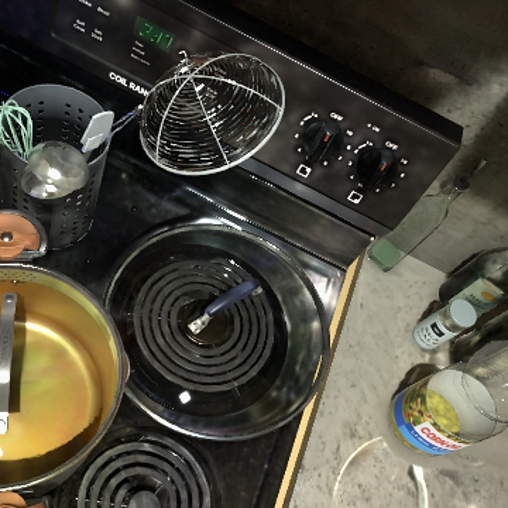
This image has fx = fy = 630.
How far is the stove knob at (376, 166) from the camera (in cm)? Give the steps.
Physical size: about 4.9 cm
Edge pixels: (358, 174), (397, 159)
Size in pixels = sqrt((397 - 358)^2 + (174 - 159)^2) = 42 px
Distance = focal length * physical size / size in pixels = 630 * 4.9 / 42 = 73.5 cm
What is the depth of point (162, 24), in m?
0.72
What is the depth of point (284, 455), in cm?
77.3
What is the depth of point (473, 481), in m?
0.89
